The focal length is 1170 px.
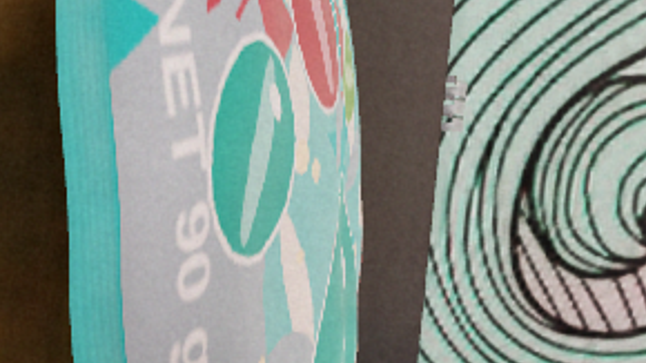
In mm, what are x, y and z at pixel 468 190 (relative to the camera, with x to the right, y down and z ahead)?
(62, 4, 508)

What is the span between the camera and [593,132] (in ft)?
1.626

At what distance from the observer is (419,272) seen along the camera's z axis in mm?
359

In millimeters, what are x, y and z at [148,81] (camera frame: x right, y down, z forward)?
(-12, -7, 77)

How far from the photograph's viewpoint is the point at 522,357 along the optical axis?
524 mm

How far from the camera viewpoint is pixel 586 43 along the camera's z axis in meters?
0.487

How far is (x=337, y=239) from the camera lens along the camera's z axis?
0.385ft

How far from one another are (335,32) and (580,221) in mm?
399

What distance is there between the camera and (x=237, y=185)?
89 millimetres

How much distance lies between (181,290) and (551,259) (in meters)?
0.442

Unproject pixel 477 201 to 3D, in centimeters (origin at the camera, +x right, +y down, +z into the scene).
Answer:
(6.6, 0.9, 50.9)

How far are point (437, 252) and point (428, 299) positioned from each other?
2.2 centimetres

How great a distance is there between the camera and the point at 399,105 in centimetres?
34.6

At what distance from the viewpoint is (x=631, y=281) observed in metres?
0.510

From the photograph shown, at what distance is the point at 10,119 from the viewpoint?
0.139 meters
